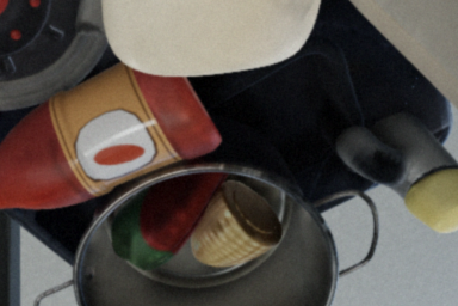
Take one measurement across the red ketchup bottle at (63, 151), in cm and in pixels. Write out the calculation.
Real size ~ 3.4 cm
Edge pixels: (44, 101), (83, 201)
Apparent size = sqrt((83 - 44)**2 + (201 - 101)**2) = 107 px
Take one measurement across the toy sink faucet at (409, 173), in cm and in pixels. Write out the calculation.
Real size ~ 2.6 cm
Edge pixels: (393, 190), (440, 143)
Apparent size = sqrt((440 - 393)**2 + (190 - 143)**2) = 66 px
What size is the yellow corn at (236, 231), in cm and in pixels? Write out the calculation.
Real size ~ 3.8 cm
Edge pixels: (214, 266), (261, 196)
Apparent size = sqrt((261 - 214)**2 + (266 - 196)**2) = 84 px
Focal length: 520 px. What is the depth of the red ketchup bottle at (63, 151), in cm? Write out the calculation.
Distance from the camera = focal length * real size / apparent size = 520 * 3.4 / 107 = 16.5 cm
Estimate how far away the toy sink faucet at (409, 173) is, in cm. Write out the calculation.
Distance from the camera = focal length * real size / apparent size = 520 * 2.6 / 66 = 20.5 cm
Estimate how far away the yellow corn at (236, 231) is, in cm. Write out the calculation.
Distance from the camera = focal length * real size / apparent size = 520 * 3.8 / 84 = 23.5 cm
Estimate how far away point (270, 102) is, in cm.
23.0
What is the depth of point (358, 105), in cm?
20.6
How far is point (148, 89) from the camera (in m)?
0.150
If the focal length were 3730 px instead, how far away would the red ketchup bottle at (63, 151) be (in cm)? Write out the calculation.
Distance from the camera = focal length * real size / apparent size = 3730 * 3.4 / 107 = 118.5 cm
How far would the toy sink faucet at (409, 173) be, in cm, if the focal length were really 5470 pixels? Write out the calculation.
Distance from the camera = focal length * real size / apparent size = 5470 * 2.6 / 66 = 215.5 cm
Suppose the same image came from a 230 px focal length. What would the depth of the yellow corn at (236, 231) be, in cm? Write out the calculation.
Distance from the camera = focal length * real size / apparent size = 230 * 3.8 / 84 = 10.4 cm
